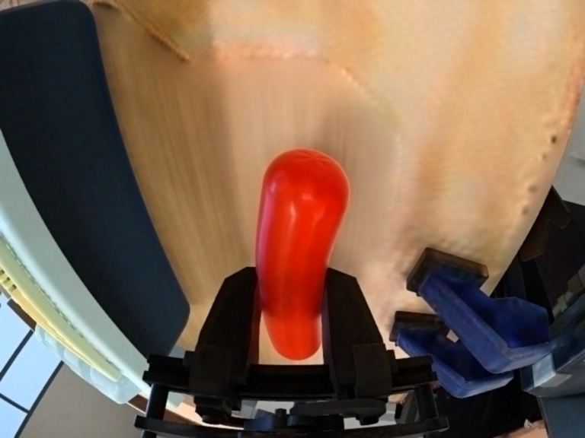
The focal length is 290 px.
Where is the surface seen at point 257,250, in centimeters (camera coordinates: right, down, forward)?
(-1.2, 1.1, 10.0)

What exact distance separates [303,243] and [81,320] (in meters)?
0.090

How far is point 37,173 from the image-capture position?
0.080 m

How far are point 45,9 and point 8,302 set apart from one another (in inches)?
20.92

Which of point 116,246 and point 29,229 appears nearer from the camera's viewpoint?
point 29,229

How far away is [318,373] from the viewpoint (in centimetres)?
8.5

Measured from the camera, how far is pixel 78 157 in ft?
0.325

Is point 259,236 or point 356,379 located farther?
point 259,236

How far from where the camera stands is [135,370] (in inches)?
4.67

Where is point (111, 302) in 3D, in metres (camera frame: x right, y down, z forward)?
(-0.093, 0.043, 0.127)

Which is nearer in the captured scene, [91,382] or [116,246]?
[116,246]

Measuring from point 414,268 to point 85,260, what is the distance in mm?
152

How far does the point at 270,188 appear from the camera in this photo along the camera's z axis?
0.081 meters

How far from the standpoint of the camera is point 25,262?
7.2 centimetres

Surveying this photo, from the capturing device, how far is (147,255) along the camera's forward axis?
0.505 ft

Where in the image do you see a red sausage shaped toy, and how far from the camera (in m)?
(308, 179), 0.076 m

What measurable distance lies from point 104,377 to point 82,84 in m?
0.171

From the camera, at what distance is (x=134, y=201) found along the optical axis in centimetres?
13.9
